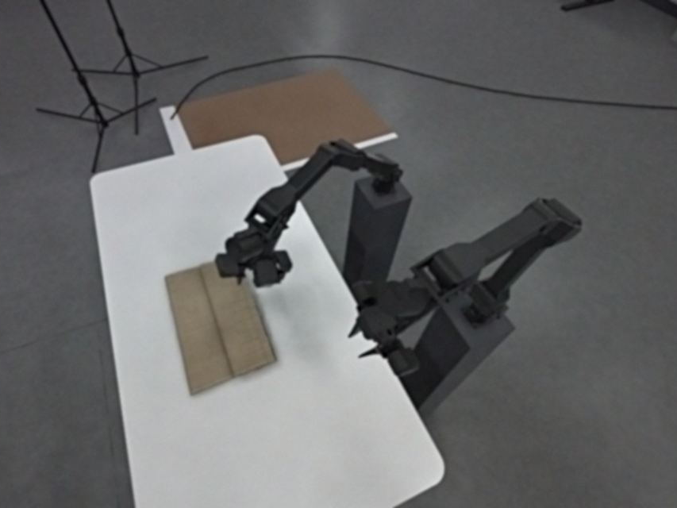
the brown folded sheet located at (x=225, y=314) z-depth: 97 centimeters
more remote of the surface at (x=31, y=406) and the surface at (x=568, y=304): the surface at (x=568, y=304)
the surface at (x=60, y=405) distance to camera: 158 centimeters
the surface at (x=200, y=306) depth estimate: 99 centimeters
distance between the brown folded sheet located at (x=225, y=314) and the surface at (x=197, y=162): 61 centimeters
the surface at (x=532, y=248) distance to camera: 80 centimeters
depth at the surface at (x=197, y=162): 131 centimeters
